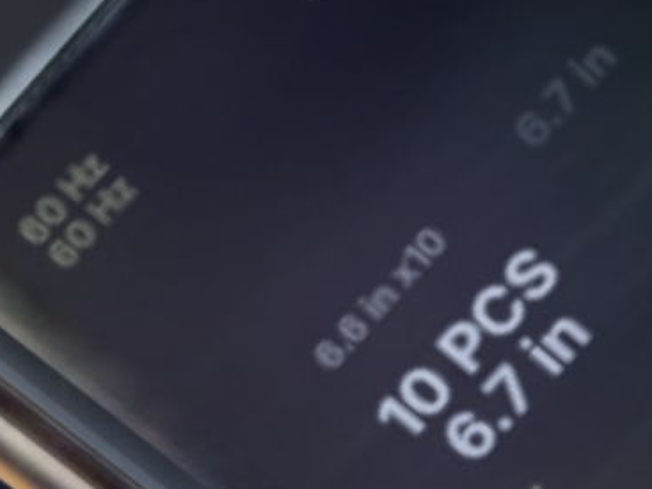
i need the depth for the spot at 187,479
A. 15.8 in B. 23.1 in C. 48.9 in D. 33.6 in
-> A
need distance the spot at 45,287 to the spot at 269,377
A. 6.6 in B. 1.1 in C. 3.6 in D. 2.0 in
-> B
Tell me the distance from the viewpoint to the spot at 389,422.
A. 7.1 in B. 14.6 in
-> B
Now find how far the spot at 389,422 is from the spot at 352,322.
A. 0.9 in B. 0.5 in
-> B
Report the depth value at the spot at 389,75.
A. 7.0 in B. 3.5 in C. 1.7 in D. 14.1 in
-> D
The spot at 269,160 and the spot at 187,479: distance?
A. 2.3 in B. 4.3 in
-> A
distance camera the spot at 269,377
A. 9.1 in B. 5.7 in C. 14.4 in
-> C
